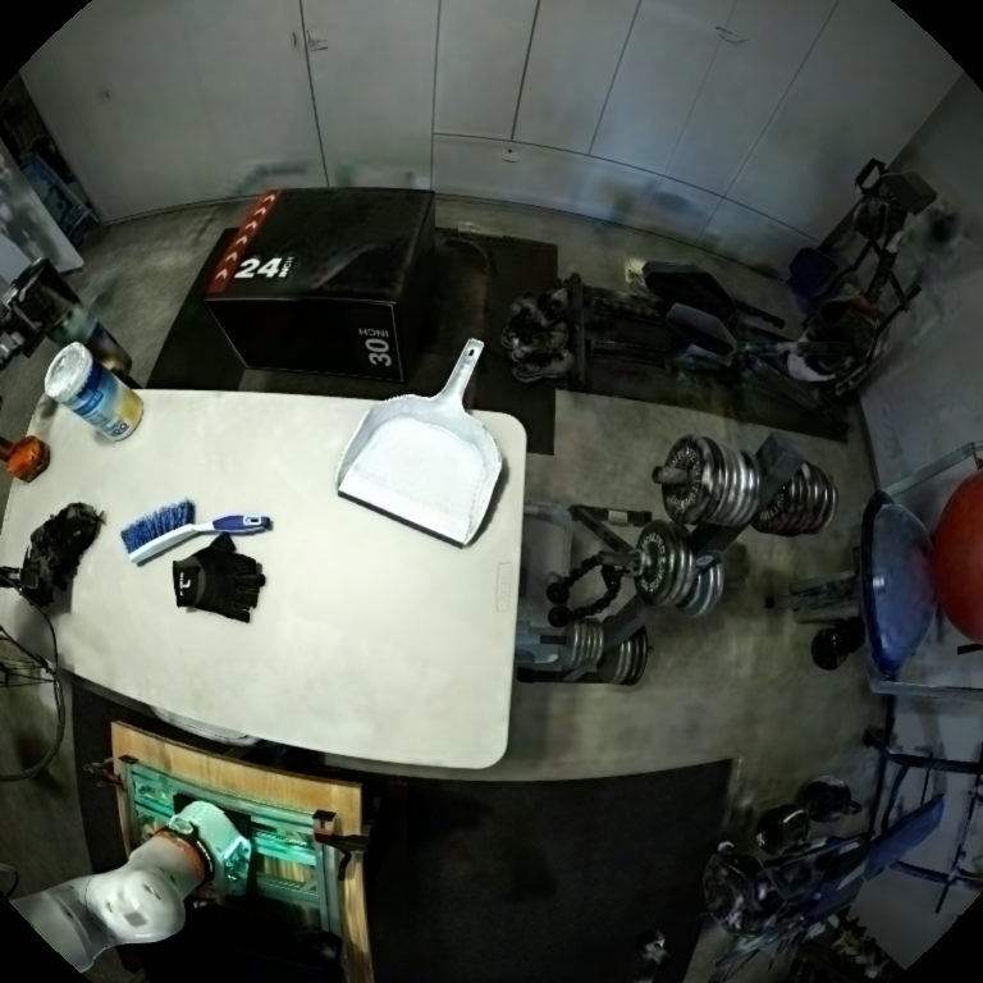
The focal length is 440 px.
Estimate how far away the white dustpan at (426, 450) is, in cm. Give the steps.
Actual size ~ 33.5 cm
Endpoints: (396, 521), (476, 340)
Apparent size = sqrt((476 - 396)**2 + (521 - 340)**2) = 198 px
Distance from the camera = focal length * actual size / apparent size = 440 * 33.5 / 198 = 74.4 cm
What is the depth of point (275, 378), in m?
1.652
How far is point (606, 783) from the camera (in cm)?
134.7
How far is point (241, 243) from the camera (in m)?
1.268
